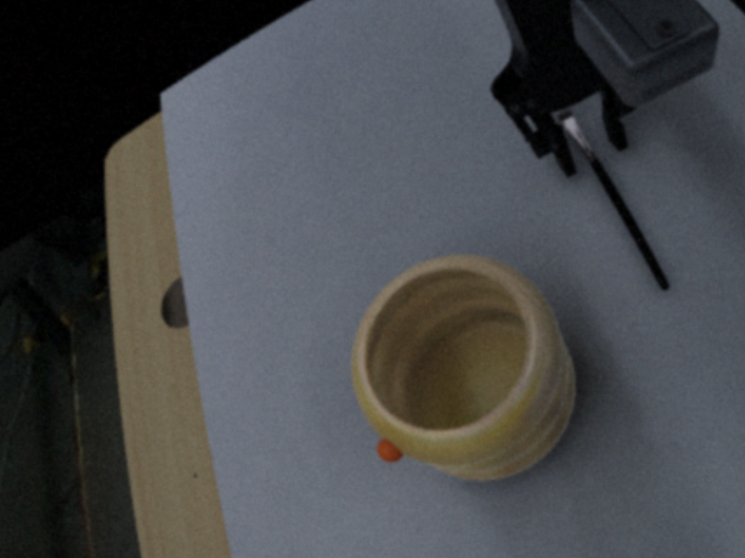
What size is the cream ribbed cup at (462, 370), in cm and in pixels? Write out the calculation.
Real size ≈ 9.8 cm
Edges: (361, 409), (559, 333)
Apparent size = sqrt((559 - 361)^2 + (409 - 333)^2) = 212 px
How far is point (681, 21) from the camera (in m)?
0.18
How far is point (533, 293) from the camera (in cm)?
28.0
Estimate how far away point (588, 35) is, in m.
0.21
